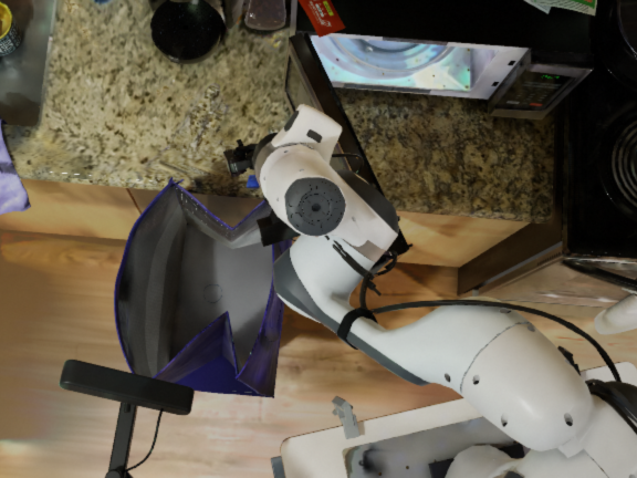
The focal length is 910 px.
Question: Could you work out the distance between the red packet at (319, 13) and the mug at (10, 26) in m?
Answer: Approximately 0.67 m

Question: From the camera's point of view, is the point at (523, 106) or the red packet at (319, 13) farther away?
Answer: The point at (523, 106)

Question: Is distance camera to the mug at (10, 26) smaller than 1 m?
Answer: No

Question: Is the point at (490, 345) more remote from the camera than the point at (542, 118)?
Answer: No

Question: what is distance of the point at (445, 221) to the camera
Use m.
Answer: Approximately 1.88 m

Question: From the camera's point of view, is the point at (199, 163) or the point at (540, 352) farther away?
Answer: The point at (199, 163)

Question: How far is the point at (542, 118) from the point at (199, 163) in m?
Answer: Approximately 0.64 m

Question: Tell me the distance from the camera to the point at (117, 23). Use m.
Answer: Approximately 1.69 m

